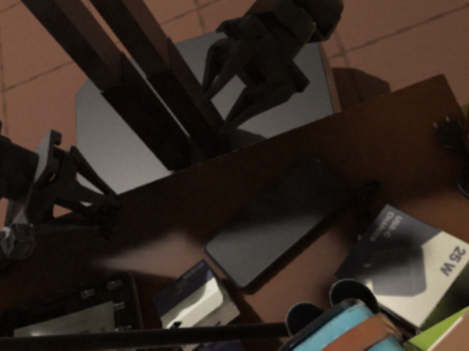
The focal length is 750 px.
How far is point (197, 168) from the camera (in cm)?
94.4
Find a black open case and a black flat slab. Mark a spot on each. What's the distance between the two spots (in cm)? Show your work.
Black open case: pixel (125, 291), depth ≈ 89.1 cm
Black flat slab: pixel (287, 197), depth ≈ 86.7 cm
Difference across the image ≈ 21.7 cm
Depth difference = 89.1 - 86.7 = 2.4 cm
Distance = √(difference across the image² + depth difference²) = √(21.7² + 2.4²) = 21.8 cm
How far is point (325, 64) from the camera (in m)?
1.677
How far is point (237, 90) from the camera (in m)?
1.694
